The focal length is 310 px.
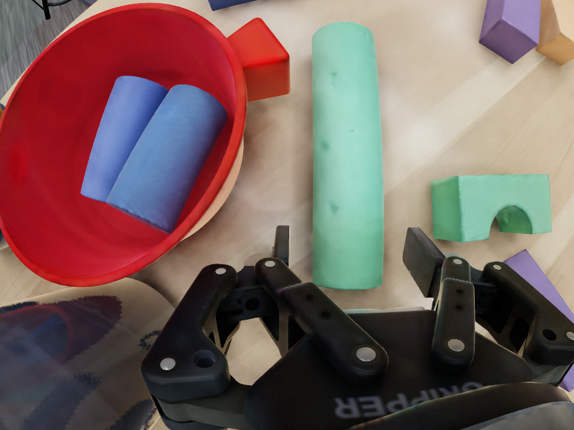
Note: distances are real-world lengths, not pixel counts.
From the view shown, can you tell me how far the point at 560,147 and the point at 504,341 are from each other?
200 mm

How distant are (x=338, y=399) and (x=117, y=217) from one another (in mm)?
184

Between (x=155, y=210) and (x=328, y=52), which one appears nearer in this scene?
(x=155, y=210)

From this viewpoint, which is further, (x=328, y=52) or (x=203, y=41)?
(x=328, y=52)

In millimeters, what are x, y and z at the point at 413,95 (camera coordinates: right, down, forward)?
(86, -82, 190)

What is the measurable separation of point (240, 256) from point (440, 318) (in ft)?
0.432

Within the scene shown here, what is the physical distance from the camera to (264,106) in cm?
19.2

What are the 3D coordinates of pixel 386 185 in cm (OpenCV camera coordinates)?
(6.3, -1.9, 18.9)

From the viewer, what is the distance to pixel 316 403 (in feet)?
0.204

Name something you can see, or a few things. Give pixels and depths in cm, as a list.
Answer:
- purple block (509, 41): 16.8 cm
- green arch block (453, 213): 16.0 cm
- long green cylinder (357, 255): 15.1 cm
- blue block (156, 198): 13.9 cm

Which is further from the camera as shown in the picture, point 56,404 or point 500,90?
point 500,90

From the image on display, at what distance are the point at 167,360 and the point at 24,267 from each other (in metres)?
0.226

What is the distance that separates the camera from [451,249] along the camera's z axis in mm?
187

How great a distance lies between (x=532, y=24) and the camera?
0.151 metres

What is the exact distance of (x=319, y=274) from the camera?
0.527 ft

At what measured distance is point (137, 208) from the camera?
134mm

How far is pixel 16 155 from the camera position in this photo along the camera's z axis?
0.131m

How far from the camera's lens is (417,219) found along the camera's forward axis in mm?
188
